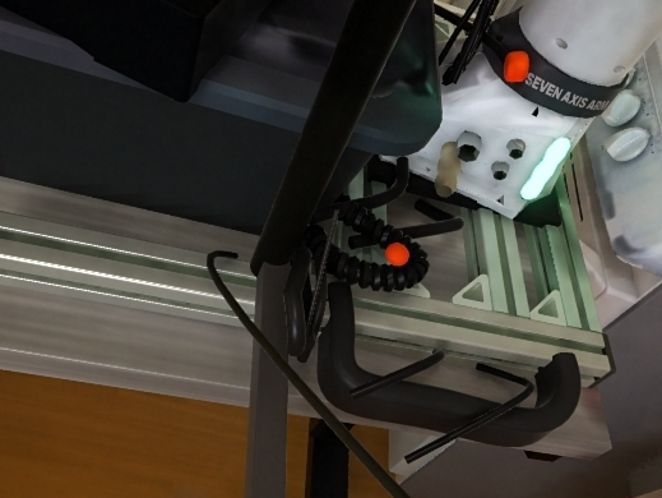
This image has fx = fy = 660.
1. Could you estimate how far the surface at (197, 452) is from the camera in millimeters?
Around 1304 mm
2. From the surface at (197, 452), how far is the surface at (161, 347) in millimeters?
Around 889 mm
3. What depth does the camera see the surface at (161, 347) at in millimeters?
Around 486 mm
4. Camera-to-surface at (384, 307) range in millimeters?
Around 525 mm
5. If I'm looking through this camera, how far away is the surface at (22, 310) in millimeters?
Around 472 mm
